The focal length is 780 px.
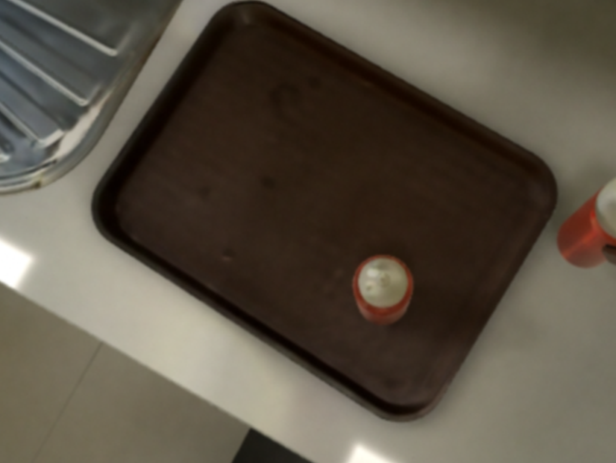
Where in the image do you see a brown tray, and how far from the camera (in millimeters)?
(305, 143), 829 millimeters

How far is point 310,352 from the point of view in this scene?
2.560 feet

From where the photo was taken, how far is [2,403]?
1.728m

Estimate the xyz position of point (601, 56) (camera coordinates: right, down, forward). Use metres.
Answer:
(0.311, -0.185, 0.820)

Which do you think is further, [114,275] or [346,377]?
[114,275]

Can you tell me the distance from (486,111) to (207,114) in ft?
0.980

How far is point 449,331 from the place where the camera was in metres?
0.779

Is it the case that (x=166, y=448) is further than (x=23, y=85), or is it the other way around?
(x=166, y=448)

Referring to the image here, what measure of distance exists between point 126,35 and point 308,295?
0.357 m

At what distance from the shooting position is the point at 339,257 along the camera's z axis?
31.63 inches

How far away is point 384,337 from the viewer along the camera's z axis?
2.573 feet

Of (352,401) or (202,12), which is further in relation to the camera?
(202,12)

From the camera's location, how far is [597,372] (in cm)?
76.2

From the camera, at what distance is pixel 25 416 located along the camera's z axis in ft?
5.636

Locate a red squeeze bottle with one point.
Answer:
[575,249]

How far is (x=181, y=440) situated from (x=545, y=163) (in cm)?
115.1

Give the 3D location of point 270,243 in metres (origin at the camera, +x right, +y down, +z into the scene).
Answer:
(-0.039, 0.013, 0.813)

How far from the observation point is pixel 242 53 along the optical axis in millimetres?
854

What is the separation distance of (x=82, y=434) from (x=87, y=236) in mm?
999
